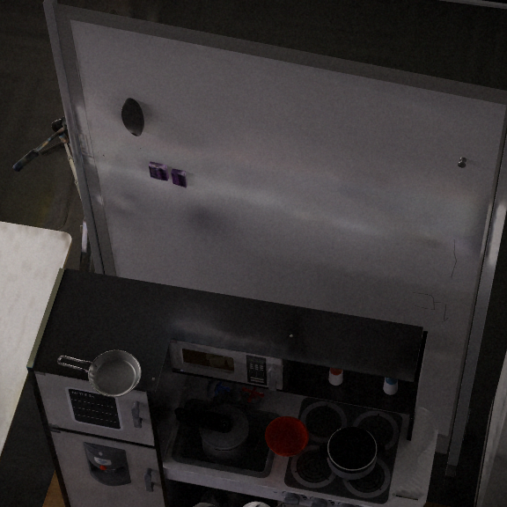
A grasp on the red bowl at 285,432 requires a jaw opening of about eleven centimetres.
